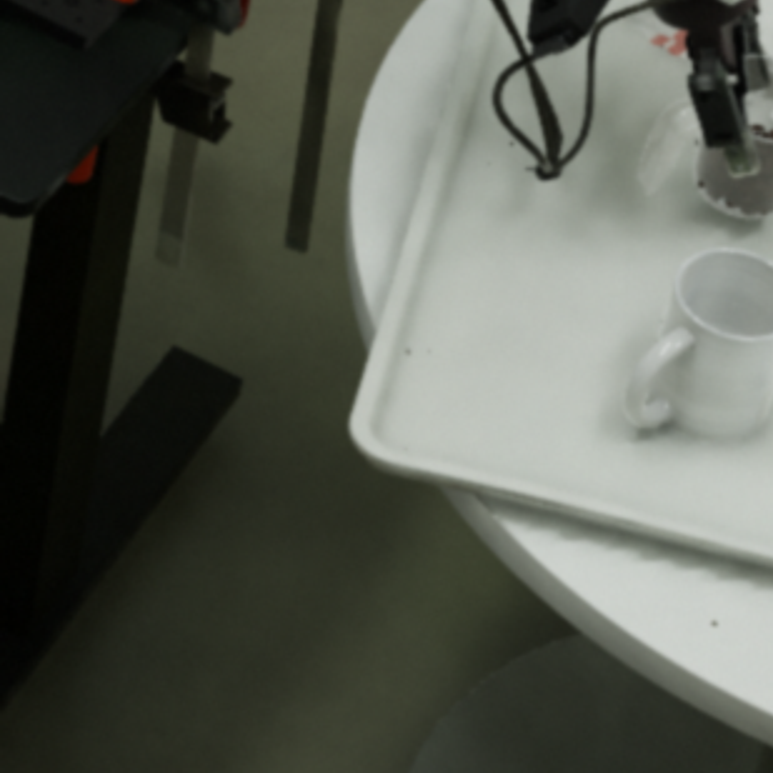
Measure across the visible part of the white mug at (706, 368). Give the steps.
Real size ~ 12.4 cm
Endpoints: (685, 435), (746, 250)
Size in the image = sqrt((746 - 685)**2 + (435 - 250)**2) = 195 px
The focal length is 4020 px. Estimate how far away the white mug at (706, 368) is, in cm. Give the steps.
Distance from the camera = focal length * real size / size in the image = 4020 * 12.4 / 195 = 255.6 cm
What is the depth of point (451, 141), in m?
2.67
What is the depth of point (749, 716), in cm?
243.0
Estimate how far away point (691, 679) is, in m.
2.43
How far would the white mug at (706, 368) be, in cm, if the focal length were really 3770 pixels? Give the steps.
Distance from the camera = focal length * real size / size in the image = 3770 * 12.4 / 195 = 239.7 cm
